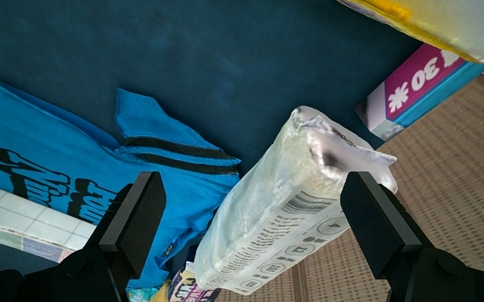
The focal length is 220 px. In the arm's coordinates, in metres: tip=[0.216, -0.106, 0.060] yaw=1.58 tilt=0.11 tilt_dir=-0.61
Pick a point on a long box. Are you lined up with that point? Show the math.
Long box: at (387, 109)
Where the gripper would land: (256, 79)
Gap right in the picture ≈ 0.105 m
Gap up in the picture ≈ -0.008 m
Picture right, in the arm's axes = (cos(yaw), sin(yaw)) = (cos(1.58), sin(1.58)) = (-0.009, 1.000)
Picture up, in the arm's axes = (-sin(yaw), cos(yaw)) = (-1.000, -0.009)
Move = gap right × picture right + gap up × picture up = 0.105 × (-0.009, 1.000) + (-0.008) × (-1.000, -0.009) = (0.007, 0.105) m
New position = tip + move = (0.216, -0.106) + (0.007, 0.105) = (0.223, -0.001) m
Length of the move = √(0.007² + 0.105²) = 0.105 m
Lined up (within 0.02 m)? 0.105 ≥ 0.02, so no
